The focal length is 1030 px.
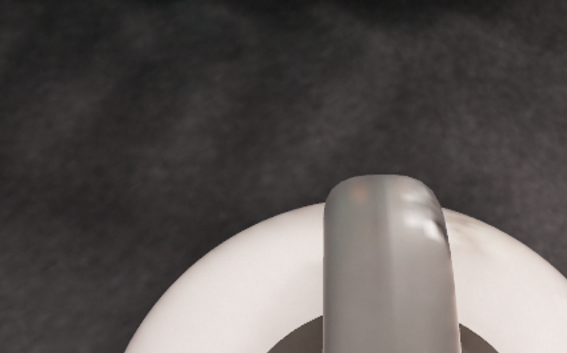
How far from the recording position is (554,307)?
19.6 centimetres

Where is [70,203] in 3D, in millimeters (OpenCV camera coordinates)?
(-54, 7, 266)

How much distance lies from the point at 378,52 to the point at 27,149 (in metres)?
0.094

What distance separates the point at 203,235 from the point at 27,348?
0.051m

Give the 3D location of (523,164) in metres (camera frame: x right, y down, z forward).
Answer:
(0.062, -0.003, 0.262)

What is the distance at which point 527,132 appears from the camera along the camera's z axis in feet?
0.869

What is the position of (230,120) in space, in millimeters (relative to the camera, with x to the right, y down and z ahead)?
(-14, -14, 270)

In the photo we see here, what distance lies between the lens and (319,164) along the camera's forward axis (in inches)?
10.44

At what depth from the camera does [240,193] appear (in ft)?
0.866

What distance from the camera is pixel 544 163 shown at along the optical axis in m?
0.262

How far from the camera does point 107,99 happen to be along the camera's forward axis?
0.273 meters

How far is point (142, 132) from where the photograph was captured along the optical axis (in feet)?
0.886

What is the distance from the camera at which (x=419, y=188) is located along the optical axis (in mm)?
157

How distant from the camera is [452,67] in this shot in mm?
271
